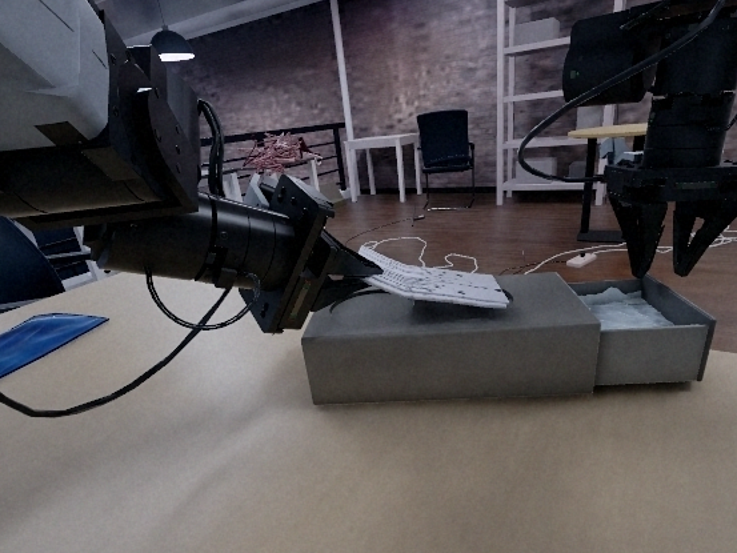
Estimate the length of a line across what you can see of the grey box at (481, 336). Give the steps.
Real size ~ 33.2 cm
Opposite edges: (301, 344), (715, 326)
Size in pixels = sqrt((715 - 301)**2 + (344 - 326)**2) = 414 px
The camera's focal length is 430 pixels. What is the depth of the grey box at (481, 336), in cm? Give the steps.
Distance from the camera = focal length * real size / size in pixels = 430 * 33.2 / 414 = 34.5 cm
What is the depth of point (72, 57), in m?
0.13
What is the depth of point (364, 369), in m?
0.36
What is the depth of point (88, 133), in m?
0.14
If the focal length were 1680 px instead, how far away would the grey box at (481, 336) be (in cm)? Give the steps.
Distance from the camera = focal length * real size / size in pixels = 1680 * 33.2 / 414 = 134.7 cm
